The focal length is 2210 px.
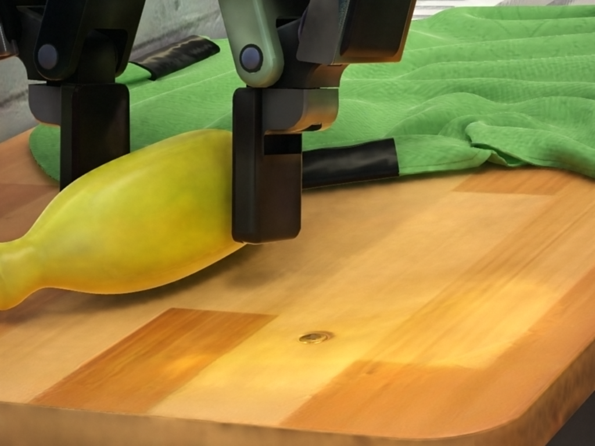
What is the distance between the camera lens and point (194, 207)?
53.9cm

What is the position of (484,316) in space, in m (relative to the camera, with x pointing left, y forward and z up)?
(-0.043, 0.506, -0.021)

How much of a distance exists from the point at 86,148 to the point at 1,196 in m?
0.096

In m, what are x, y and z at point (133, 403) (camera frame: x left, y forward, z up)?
(0.035, 0.470, -0.038)

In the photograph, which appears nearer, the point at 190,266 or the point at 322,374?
the point at 322,374

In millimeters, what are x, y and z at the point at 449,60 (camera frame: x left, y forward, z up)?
(-52, 762, 56)

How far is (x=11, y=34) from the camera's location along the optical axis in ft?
1.848

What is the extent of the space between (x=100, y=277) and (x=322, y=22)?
8.1 centimetres

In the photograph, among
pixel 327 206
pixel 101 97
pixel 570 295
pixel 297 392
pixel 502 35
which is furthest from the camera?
pixel 502 35

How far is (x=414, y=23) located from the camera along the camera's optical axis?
2.748ft

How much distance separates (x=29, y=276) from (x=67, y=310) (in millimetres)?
17

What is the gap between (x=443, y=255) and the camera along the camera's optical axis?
0.554 m

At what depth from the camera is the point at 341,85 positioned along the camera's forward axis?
0.729 meters

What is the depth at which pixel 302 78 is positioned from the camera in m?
0.524

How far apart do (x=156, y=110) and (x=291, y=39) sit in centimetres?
19.5

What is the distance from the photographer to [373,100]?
2.348 feet

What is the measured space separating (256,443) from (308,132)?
22.9 cm

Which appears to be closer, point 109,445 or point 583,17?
point 109,445

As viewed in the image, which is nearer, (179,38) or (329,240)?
(329,240)

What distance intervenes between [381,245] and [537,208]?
4.8 cm

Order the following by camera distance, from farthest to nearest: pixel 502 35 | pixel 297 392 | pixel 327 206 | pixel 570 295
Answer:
pixel 502 35, pixel 327 206, pixel 570 295, pixel 297 392

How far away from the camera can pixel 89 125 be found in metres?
0.560

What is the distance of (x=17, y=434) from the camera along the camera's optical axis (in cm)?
47.9
